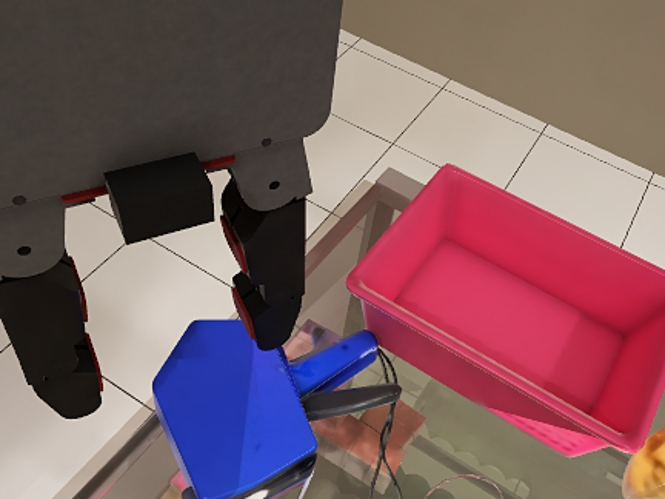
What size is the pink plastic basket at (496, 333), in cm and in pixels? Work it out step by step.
Real span ≈ 25.7 cm
Edge pixels: (374, 243), (664, 388)
Span in the image = sqrt((664 - 374)^2 + (388 - 243)^2) = 324 px
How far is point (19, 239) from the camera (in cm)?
28.9
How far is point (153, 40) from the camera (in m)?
0.246
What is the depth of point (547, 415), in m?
0.519
